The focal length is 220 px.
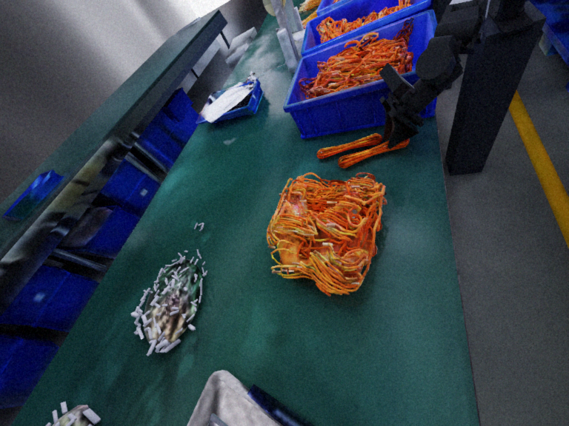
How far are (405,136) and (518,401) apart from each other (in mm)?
985

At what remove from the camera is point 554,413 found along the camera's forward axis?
705mm

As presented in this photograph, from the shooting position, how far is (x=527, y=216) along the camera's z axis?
100.7cm

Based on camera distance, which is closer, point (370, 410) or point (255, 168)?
point (370, 410)

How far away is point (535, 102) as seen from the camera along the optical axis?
1281 mm

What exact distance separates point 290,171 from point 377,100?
0.33 metres

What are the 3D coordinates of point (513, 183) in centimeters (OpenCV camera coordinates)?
(115.2, -14.7, 110.1)

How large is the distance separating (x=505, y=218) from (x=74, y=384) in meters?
1.77

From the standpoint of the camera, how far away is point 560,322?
0.80 meters

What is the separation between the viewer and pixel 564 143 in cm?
110.6

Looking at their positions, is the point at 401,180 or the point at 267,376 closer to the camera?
the point at 267,376

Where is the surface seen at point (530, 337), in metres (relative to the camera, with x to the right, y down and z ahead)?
(0.908, 0.462, 0.810)

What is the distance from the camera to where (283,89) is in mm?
1100

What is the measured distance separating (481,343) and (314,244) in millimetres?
887

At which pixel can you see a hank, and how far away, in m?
[307,249], 0.511 m

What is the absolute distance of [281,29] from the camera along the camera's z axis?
3.282 feet

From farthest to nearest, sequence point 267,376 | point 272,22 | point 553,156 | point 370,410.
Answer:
point 272,22
point 553,156
point 267,376
point 370,410

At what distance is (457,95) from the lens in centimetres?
153.6
